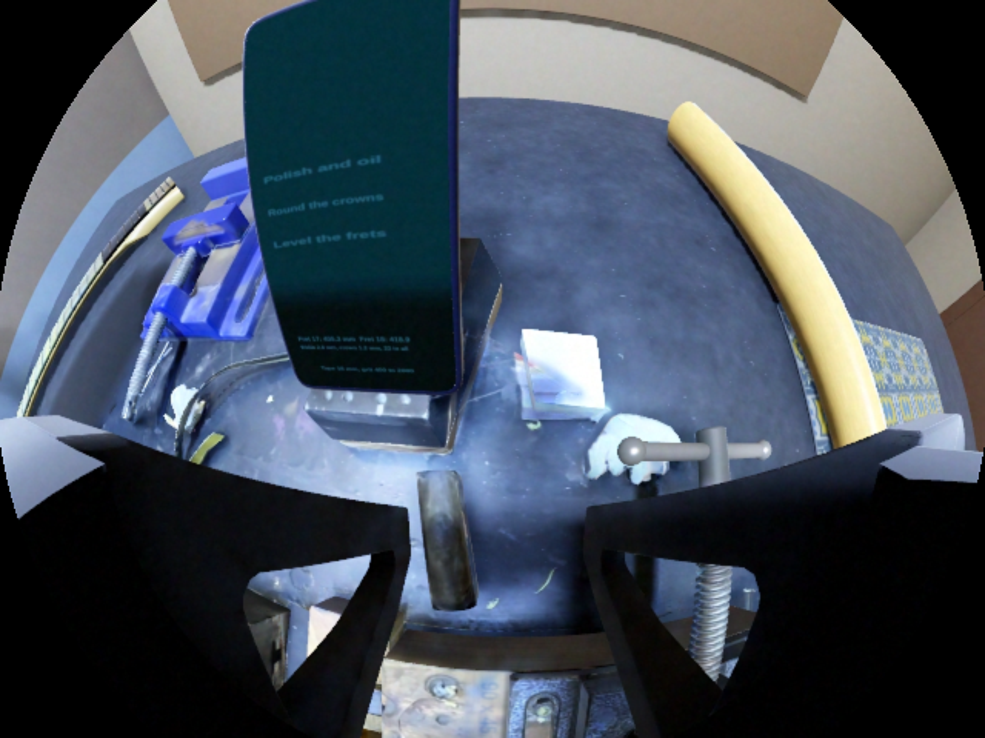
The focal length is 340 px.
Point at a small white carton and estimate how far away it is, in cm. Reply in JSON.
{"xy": [554, 391], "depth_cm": 17.6}
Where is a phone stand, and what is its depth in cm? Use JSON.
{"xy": [413, 415], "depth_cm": 13.2}
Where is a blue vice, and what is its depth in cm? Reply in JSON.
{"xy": [194, 297], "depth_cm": 19.5}
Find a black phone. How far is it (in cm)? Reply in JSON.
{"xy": [337, 183], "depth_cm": 8.8}
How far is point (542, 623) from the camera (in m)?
0.143
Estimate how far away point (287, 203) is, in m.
0.090
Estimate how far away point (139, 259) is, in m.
0.265
